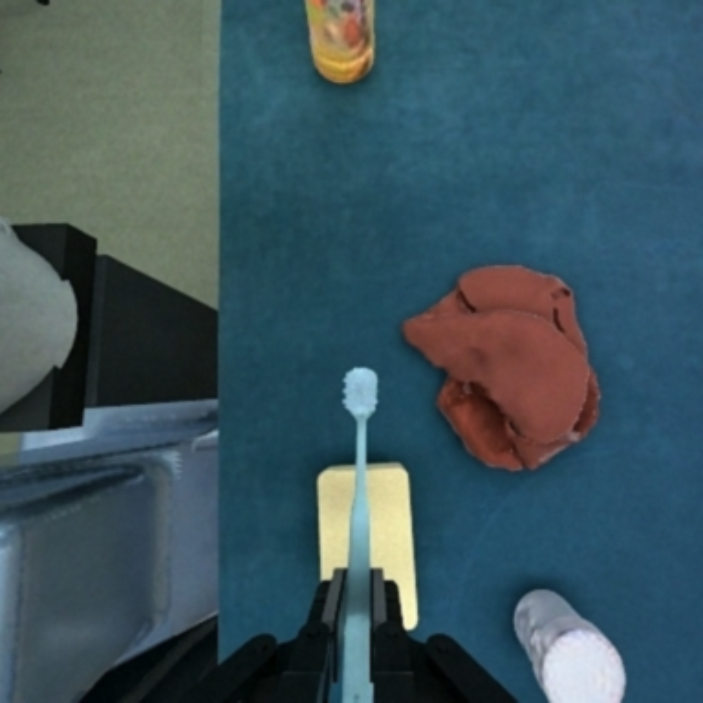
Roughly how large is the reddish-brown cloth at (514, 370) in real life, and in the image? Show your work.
Actual span ≈ 16.4 cm
Endpoints: (468, 272), (554, 453)
Apparent span = √((554 − 468)² + (453 − 272)²) = 200 px
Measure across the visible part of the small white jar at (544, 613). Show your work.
Actual span ≈ 4.5 cm
Endpoints: (518, 637), (562, 598)
Apparent span = √((562 − 518)² + (637 − 598)²) = 59 px
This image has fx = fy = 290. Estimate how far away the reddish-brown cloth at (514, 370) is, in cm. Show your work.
Depth = focal length × actual span ÷ apparent span = 290 × 16.4 ÷ 200 = 23.8 cm
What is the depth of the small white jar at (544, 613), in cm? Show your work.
Depth = focal length × actual span ÷ apparent span = 290 × 4.5 ÷ 59 = 22.1 cm
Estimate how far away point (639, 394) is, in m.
0.261
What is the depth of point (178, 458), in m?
0.411
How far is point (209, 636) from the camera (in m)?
0.447
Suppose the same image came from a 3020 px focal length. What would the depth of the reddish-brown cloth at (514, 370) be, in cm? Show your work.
Depth = focal length × actual span ÷ apparent span = 3020 × 16.4 ÷ 200 = 247.6 cm
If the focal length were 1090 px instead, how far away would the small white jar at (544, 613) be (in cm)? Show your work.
Depth = focal length × actual span ÷ apparent span = 1090 × 4.5 ÷ 59 = 83.1 cm
